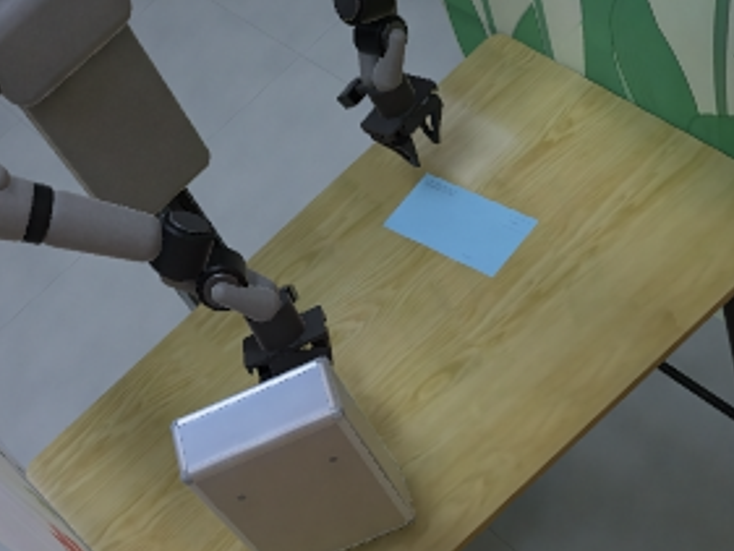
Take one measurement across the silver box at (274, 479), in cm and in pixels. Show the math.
True size ≈ 21.6 cm
Edge pixels: (209, 508), (378, 435)
Size in pixels = √((378 - 209)² + (508 - 435)²) = 184 px
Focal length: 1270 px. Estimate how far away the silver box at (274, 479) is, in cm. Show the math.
Distance from the camera = focal length · true size / size in pixels = 1270 · 21.6 / 184 = 149.1 cm
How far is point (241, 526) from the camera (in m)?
1.483
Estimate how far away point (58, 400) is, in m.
2.951
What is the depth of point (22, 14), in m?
1.479
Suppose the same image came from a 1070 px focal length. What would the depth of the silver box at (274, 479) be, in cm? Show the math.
Distance from the camera = focal length · true size / size in pixels = 1070 · 21.6 / 184 = 125.6 cm
